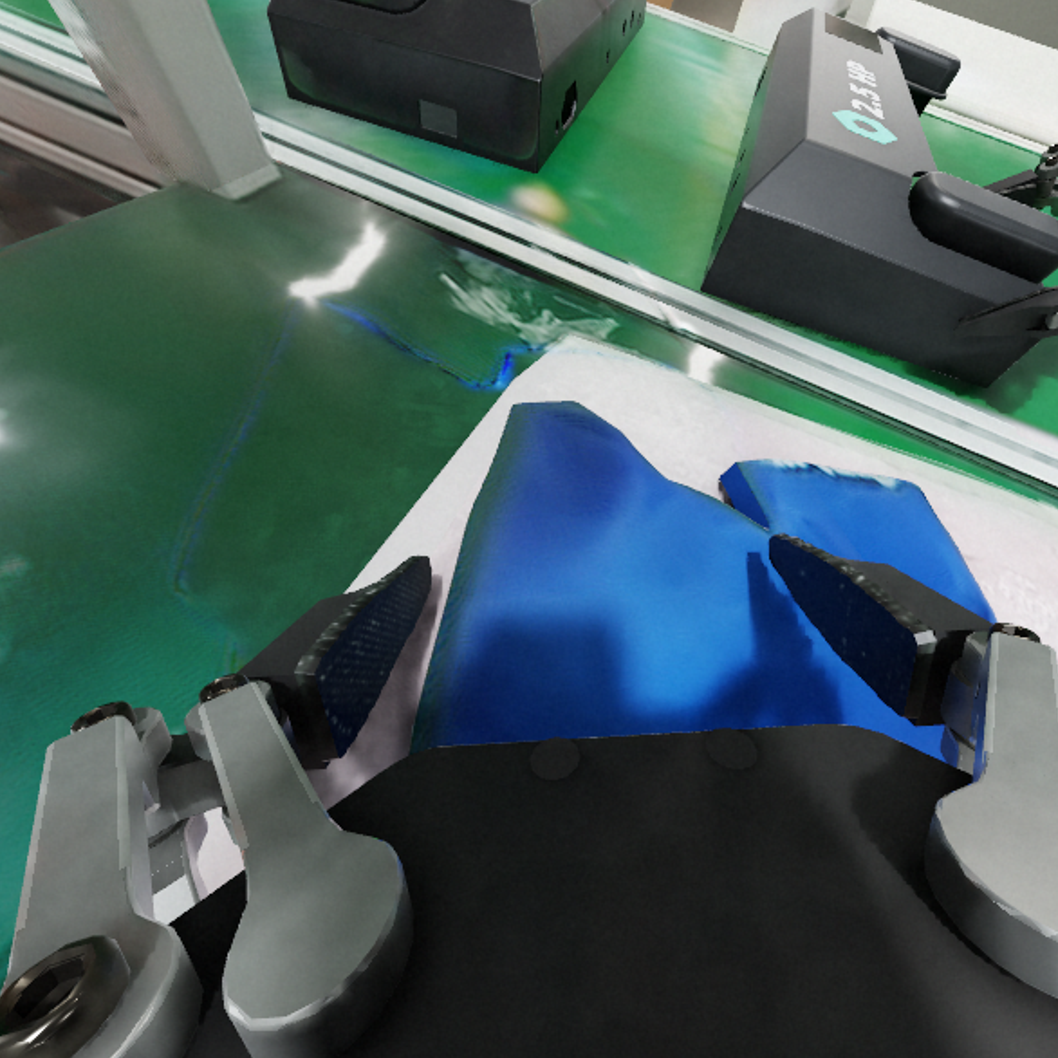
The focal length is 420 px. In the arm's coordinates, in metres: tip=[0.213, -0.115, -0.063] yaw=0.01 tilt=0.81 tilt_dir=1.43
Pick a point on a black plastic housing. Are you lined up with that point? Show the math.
Black plastic housing: at (889, 291)
Going straight down, the gripper lands at: (592, 555)
Error right in the picture ≈ 0.185 m
Error up in the picture ≈ 0.159 m
Picture right, in the arm's axes = (cos(yaw), sin(yaw)) = (cos(0.01), sin(0.01)) = (1.000, 0.010)
Picture up, in the arm's axes = (-sin(yaw), cos(yaw)) = (-0.010, 1.000)
Move = error right * picture right + error up * picture up = 0.185 * (1.000, 0.010) + 0.159 * (-0.010, 1.000) = (0.183, 0.161) m
Target = tip + move = (0.213, -0.115) + (0.183, 0.161) = (0.396, 0.046) m
Distance to move = sqrt(0.183^2 + 0.161^2) = 0.244 m
Lined up (within 0.02 m)? 0.244 >= 0.02, so no
